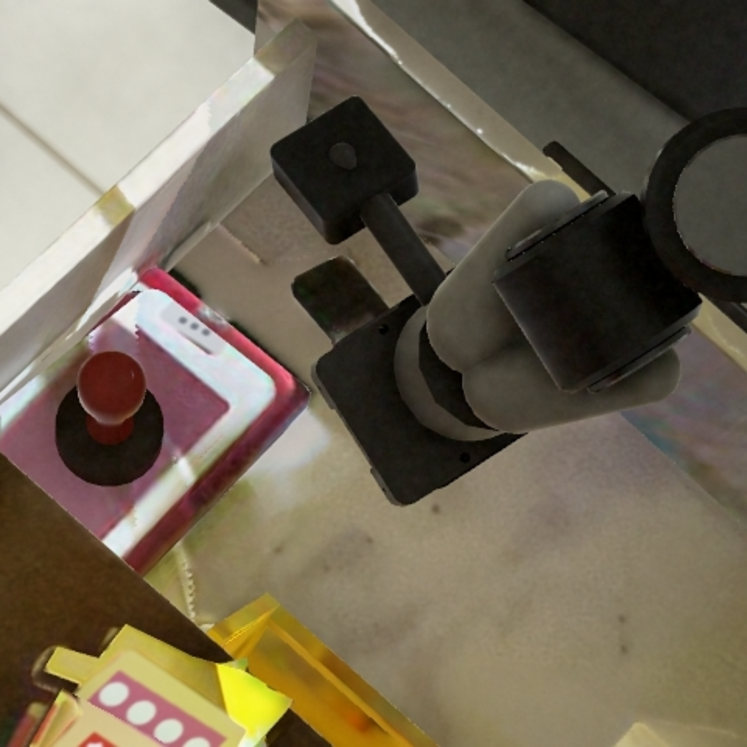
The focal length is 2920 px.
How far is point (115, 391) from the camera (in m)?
1.121
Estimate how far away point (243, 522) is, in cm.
121.2
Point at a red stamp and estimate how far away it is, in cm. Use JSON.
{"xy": [94, 445], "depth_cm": 116.8}
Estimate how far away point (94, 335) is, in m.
1.202
